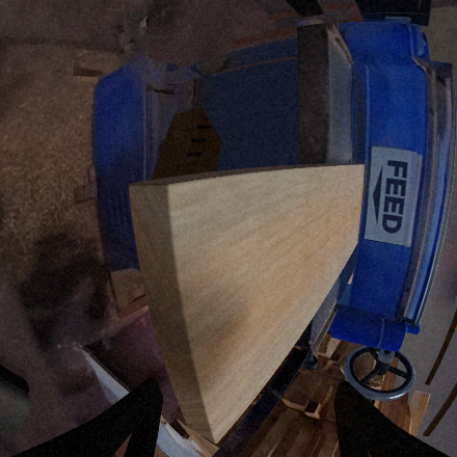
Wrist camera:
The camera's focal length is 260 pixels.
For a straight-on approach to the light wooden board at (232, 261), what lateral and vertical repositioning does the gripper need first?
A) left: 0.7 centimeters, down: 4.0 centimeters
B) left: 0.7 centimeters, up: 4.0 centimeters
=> B
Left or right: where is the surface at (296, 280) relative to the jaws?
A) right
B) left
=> A
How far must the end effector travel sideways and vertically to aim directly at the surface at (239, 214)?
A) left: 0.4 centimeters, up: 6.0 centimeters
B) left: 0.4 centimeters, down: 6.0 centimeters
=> A
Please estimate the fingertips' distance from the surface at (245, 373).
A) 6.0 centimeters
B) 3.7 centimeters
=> A
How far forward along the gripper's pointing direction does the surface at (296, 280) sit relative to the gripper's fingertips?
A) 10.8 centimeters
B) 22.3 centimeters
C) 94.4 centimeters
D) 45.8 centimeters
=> A
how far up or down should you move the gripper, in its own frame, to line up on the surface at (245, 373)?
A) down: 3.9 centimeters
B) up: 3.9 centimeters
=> A
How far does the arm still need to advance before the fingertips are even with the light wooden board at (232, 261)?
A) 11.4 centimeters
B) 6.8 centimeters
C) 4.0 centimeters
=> C
